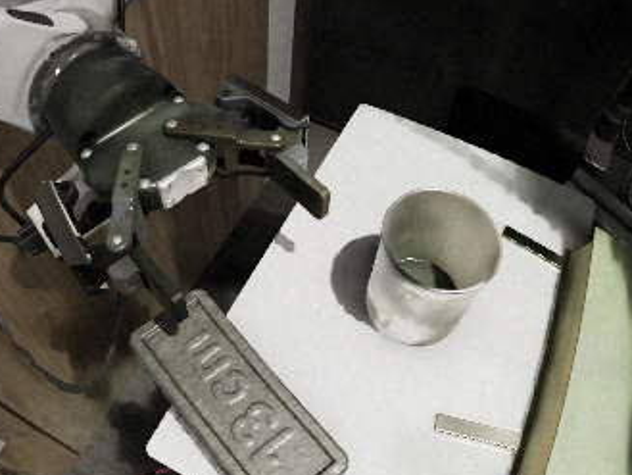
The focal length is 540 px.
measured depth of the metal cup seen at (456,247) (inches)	12.1
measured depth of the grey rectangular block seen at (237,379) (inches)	10.2
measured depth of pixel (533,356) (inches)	11.9
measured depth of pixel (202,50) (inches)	36.3
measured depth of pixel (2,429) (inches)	30.4
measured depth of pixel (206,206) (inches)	49.5
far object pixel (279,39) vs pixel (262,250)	pixel (262,250)
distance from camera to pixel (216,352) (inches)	10.5
